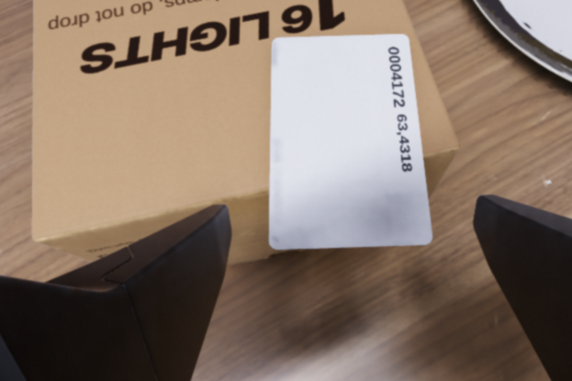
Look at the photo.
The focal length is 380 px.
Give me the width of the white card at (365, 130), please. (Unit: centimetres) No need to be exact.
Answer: About 5 cm.
